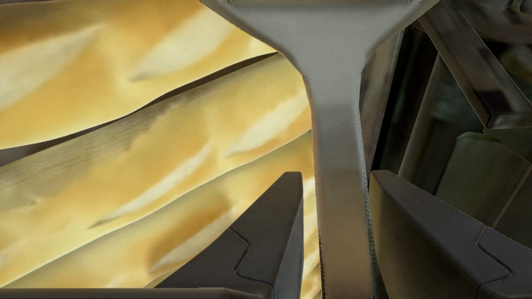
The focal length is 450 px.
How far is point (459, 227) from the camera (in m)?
0.072
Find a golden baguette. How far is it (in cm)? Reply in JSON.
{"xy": [110, 193], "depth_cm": 27.3}
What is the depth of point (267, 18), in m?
0.121
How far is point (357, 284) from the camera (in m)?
0.089
